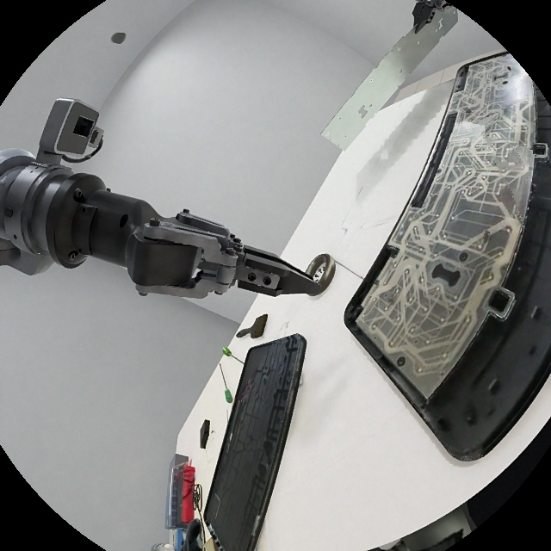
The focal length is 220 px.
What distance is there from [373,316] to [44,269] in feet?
1.00

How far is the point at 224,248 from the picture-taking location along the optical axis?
0.426ft

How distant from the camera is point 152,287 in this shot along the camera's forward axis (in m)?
0.11

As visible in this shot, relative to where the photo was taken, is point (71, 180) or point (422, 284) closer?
point (71, 180)

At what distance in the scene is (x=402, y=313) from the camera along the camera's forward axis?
0.535 ft

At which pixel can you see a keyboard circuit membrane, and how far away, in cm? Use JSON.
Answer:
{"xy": [488, 194], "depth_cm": 11.3}

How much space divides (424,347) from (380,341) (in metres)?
0.04

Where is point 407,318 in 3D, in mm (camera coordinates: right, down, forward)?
(107, 35, 156)

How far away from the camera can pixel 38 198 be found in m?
0.08

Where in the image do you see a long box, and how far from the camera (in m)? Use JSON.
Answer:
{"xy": [172, 492], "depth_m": 0.368}

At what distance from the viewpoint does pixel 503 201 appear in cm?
9.9

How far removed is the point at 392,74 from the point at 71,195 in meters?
0.45

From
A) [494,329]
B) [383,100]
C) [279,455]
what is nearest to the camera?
[494,329]

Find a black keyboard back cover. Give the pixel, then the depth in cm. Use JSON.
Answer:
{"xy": [251, 478], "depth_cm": 22.4}

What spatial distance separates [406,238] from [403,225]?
19 mm

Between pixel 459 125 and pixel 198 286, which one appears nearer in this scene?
pixel 198 286

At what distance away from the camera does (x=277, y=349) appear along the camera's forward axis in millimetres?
355

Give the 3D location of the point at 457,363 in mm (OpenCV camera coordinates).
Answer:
(119, 58, 103)

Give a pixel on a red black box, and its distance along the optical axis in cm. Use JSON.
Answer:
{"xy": [184, 510], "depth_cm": 29.2}

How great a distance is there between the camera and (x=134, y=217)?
0.370 ft

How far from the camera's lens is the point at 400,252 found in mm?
193

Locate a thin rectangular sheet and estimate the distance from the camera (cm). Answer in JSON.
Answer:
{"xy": [387, 72], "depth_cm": 21.5}

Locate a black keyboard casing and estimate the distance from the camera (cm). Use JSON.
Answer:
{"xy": [499, 391], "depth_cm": 6.7}
